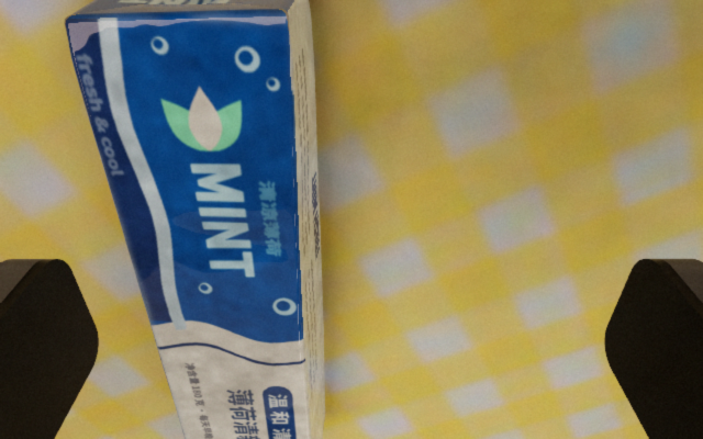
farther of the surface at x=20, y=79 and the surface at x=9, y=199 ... the surface at x=9, y=199
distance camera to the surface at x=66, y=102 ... 17.0 centimeters
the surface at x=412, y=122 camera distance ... 17.5 centimeters
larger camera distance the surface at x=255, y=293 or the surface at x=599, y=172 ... the surface at x=599, y=172
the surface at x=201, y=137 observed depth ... 13.0 centimeters
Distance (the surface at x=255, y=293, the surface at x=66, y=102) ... 9.6 centimeters
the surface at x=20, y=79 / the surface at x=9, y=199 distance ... 5.4 centimeters
